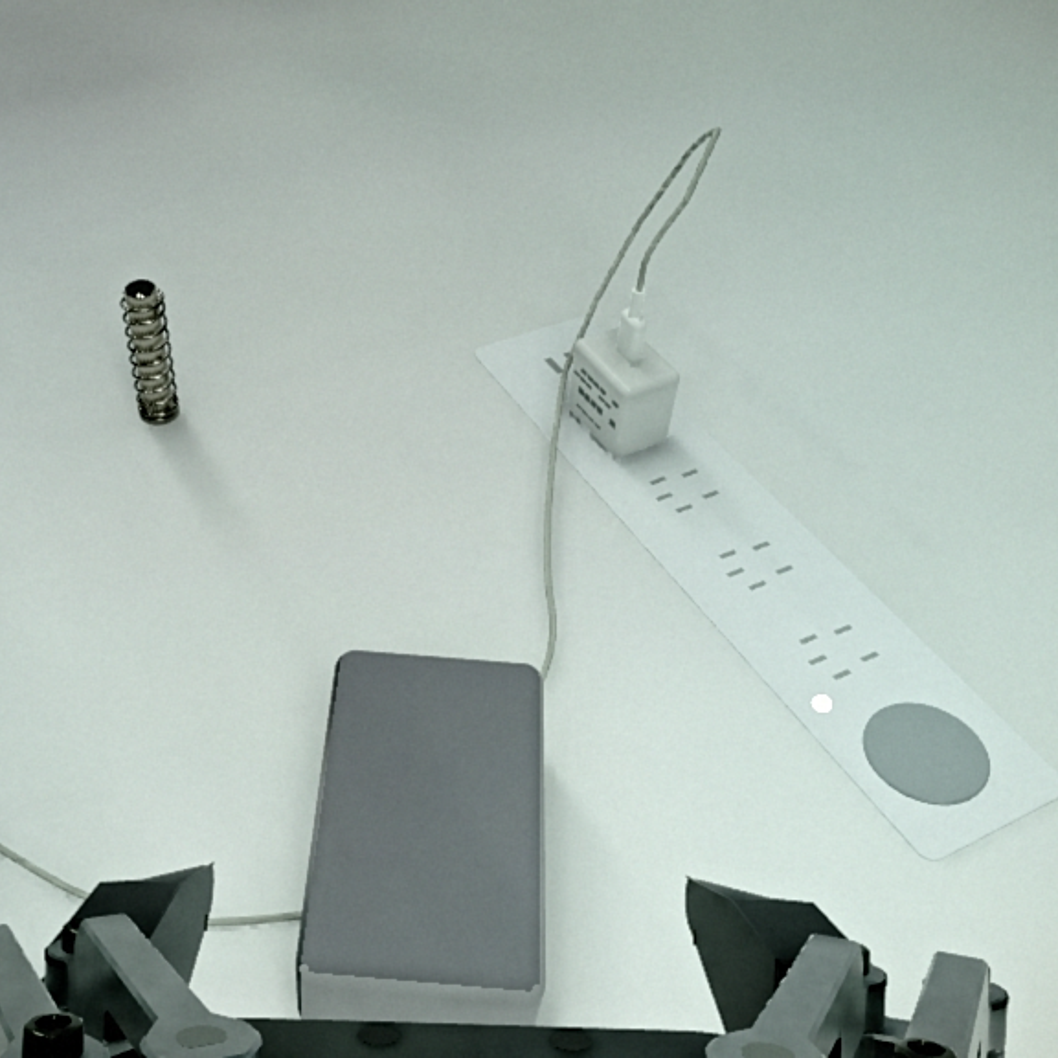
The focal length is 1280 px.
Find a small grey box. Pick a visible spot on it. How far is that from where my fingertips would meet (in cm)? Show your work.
Where the fingertips would meet: pixel (445, 871), depth ≈ 22.9 cm
Small grey box: pixel (423, 860), depth ≈ 32.0 cm
Ahead = object depth − fingertip depth = 32.0 − 22.9 = 9.1 cm
Right of the fingertips ≈ -0.2 cm
Down from the fingertips ≈ 2.1 cm
Distance = √(ahead² + right² + down²) = √(9.1² + (-0.2)² + 2.1²) = 9.3 cm
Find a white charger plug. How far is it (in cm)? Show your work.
Pixel: (610, 399)
Opposite edges: (599, 332), (646, 445)
Apparent size = √((646 − 599)² + (445 − 332)²) = 122 px
Physical size ≈ 4.6 cm
Distance = focal length × physical size / apparent size = 1280 × 4.6 / 122 = 48.3 cm
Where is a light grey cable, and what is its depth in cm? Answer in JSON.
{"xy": [550, 592], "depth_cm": 42.7}
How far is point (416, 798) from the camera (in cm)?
33.2
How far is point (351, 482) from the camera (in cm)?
47.2
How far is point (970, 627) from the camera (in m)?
0.42
